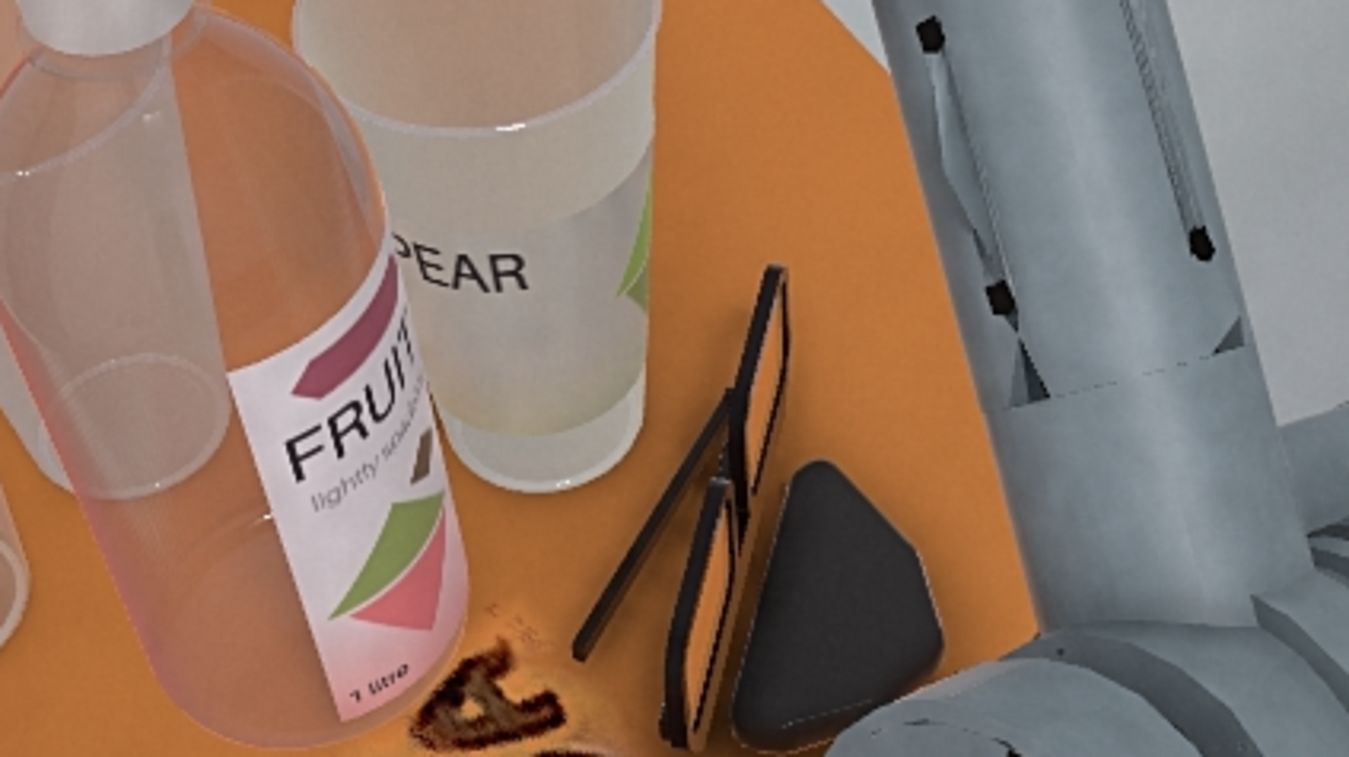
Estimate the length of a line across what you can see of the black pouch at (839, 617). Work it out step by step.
Actual span ~ 5.0 cm
Edges: (760, 597), (944, 645)
Span in the image = sqrt((944 - 760)**2 + (645 - 597)**2) = 190 px
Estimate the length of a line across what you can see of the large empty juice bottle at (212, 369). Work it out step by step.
Actual span ~ 8.0 cm
Edges: (41, 414), (409, 318)
Span in the image = sqrt((409 - 41)**2 + (414 - 318)**2) = 380 px
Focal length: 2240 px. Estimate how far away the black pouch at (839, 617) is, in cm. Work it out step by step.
Distance from the camera = focal length * actual span / span in the image = 2240 * 5.0 / 190 = 58.9 cm
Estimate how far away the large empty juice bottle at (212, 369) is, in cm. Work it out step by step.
Distance from the camera = focal length * actual span / span in the image = 2240 * 8.0 / 380 = 47.2 cm
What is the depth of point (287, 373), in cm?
46.3
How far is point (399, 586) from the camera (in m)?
0.54
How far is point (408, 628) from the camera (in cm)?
54.9
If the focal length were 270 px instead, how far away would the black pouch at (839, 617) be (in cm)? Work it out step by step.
Distance from the camera = focal length * actual span / span in the image = 270 * 5.0 / 190 = 7.1 cm
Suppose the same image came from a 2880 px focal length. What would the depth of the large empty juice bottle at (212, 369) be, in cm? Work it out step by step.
Distance from the camera = focal length * actual span / span in the image = 2880 * 8.0 / 380 = 60.6 cm
